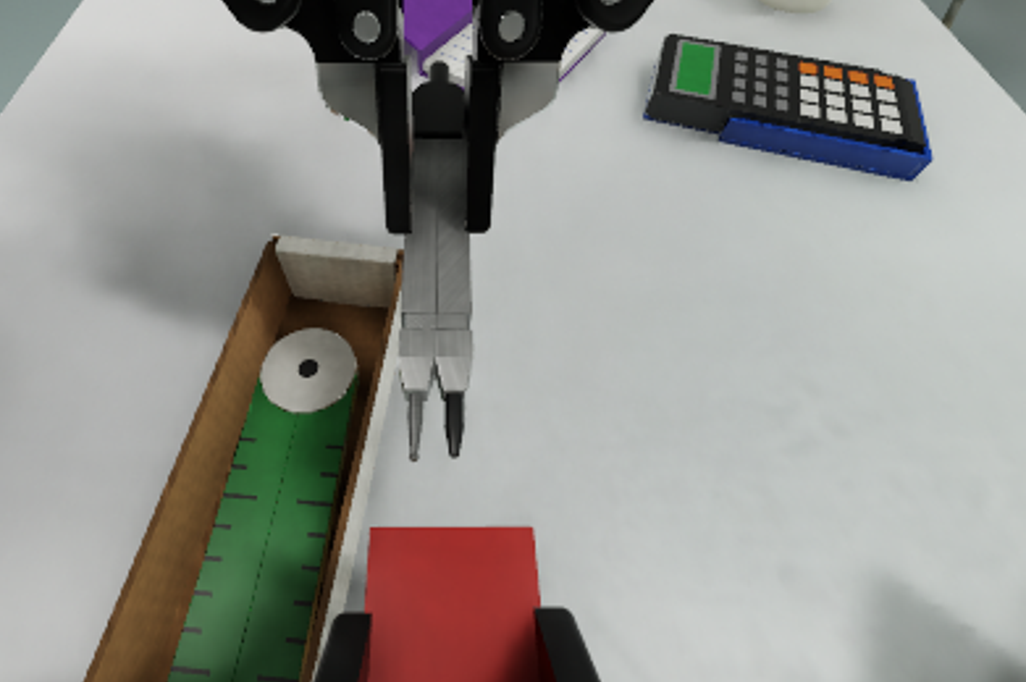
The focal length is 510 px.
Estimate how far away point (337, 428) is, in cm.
18.8
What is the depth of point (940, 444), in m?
0.20
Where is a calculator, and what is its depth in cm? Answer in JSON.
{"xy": [701, 90], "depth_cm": 27.9}
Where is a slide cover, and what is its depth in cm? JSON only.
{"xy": [801, 145], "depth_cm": 27.1}
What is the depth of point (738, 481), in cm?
18.8
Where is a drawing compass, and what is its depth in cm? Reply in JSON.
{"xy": [436, 190], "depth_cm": 13.3}
